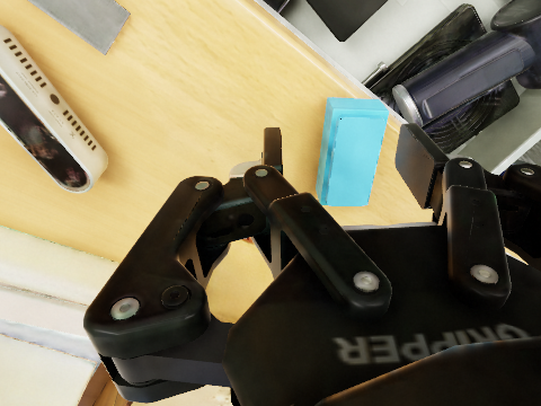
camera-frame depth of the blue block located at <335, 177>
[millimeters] 213
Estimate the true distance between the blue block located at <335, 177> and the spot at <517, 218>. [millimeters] 108
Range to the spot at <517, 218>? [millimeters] 116
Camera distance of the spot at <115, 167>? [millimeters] 230
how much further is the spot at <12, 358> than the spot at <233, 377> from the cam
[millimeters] 152
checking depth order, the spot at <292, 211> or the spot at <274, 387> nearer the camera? spot at <274, 387>
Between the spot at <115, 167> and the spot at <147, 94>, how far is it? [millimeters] 53
